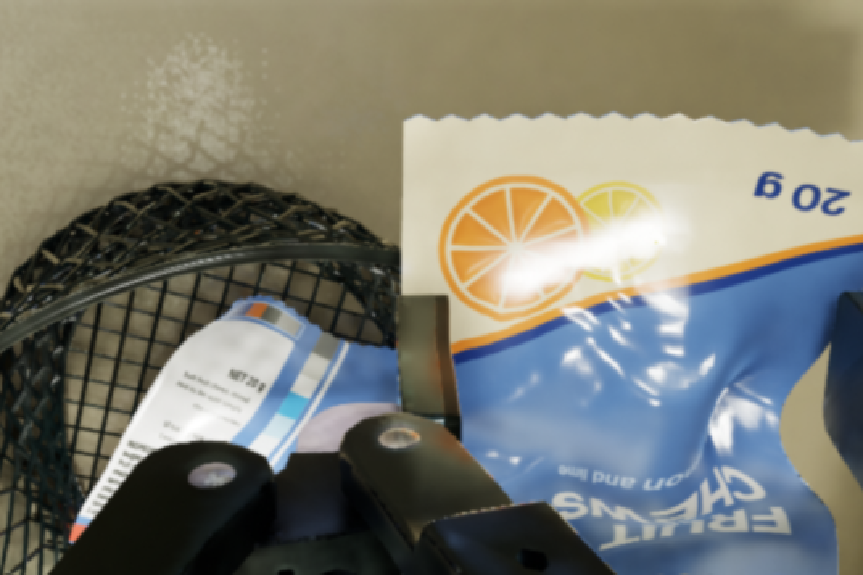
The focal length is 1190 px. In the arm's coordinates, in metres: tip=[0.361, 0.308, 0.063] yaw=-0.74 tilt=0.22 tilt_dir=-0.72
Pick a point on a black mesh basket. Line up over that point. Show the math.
Black mesh basket: pixel (78, 285)
Where the gripper would land: (407, 105)
Error right in the picture ≈ -0.079 m
Error up in the picture ≈ -0.007 m
Picture right, in the arm's axes = (cos(yaw), sin(yaw)) = (cos(-0.74), sin(-0.74)) = (0.738, -0.674)
Picture up, in the arm's axes = (-sin(yaw), cos(yaw)) = (0.674, 0.738)
Move = error right × picture right + error up × picture up = -0.079 × (0.738, -0.674) + (-0.007) × (0.674, 0.738) = (-0.063, 0.048) m
Goal = tip + move = (0.361, 0.308) + (-0.063, 0.048) = (0.298, 0.356) m
Length of the move = √((-0.063)² + 0.048²) = 0.079 m
Lined up already (within 0.02 m)? 0.079 ≥ 0.02, so no
